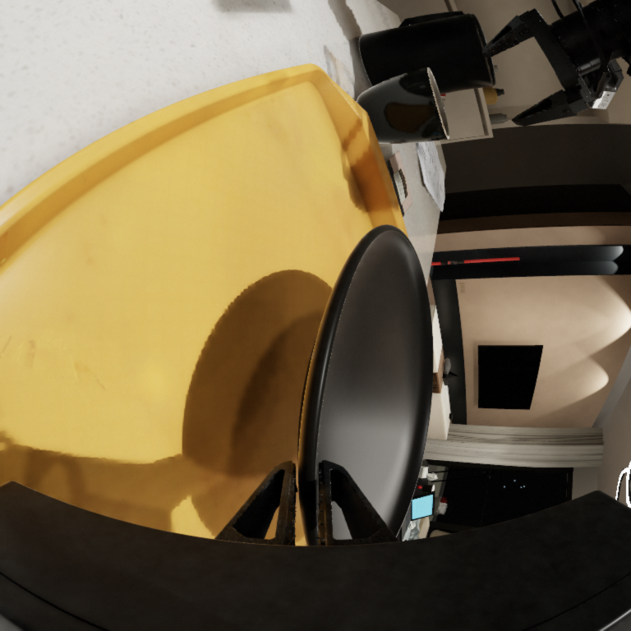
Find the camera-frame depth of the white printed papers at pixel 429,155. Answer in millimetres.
711

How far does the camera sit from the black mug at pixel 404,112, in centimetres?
28.6

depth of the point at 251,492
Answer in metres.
0.174

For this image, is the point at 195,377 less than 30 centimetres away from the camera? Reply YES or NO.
YES

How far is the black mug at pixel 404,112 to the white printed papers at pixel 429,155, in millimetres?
503

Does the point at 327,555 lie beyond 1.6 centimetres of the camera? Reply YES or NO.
YES

